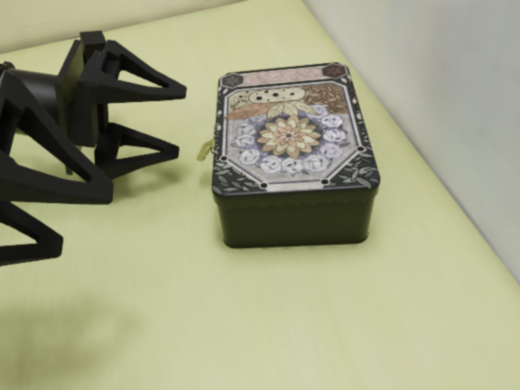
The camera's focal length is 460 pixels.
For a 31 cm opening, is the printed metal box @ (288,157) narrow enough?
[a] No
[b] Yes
b

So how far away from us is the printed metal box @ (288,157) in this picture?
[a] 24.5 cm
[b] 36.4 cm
b

